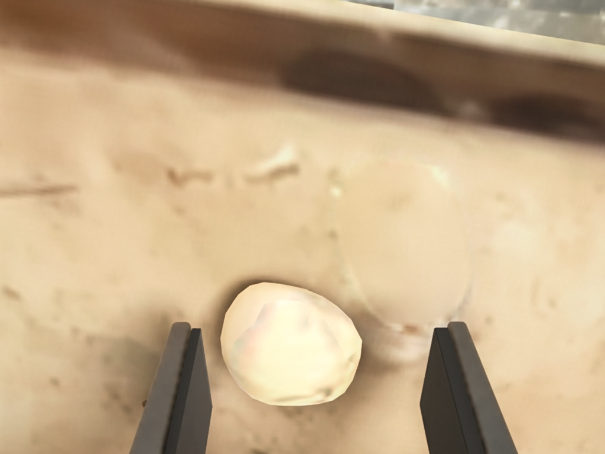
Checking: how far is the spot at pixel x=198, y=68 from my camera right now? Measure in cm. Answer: 14.2
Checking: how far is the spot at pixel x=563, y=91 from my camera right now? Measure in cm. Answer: 14.4
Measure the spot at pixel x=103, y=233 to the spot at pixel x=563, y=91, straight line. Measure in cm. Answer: 12.8
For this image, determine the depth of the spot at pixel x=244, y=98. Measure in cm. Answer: 14.4
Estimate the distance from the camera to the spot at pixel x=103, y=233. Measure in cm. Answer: 15.4
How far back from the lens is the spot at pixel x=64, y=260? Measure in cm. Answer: 15.6
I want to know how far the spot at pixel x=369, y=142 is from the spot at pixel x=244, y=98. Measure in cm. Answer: 3.4
